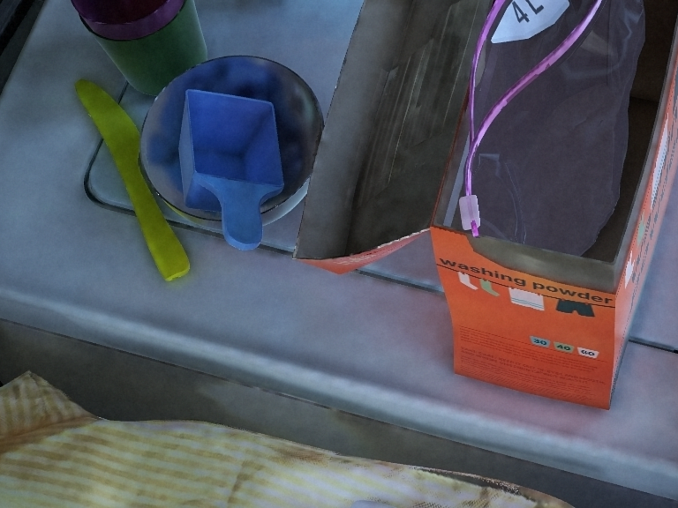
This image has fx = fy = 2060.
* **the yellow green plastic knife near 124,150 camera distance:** 1.40 metres.
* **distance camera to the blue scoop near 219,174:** 1.37 metres.
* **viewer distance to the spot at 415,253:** 1.34 metres.
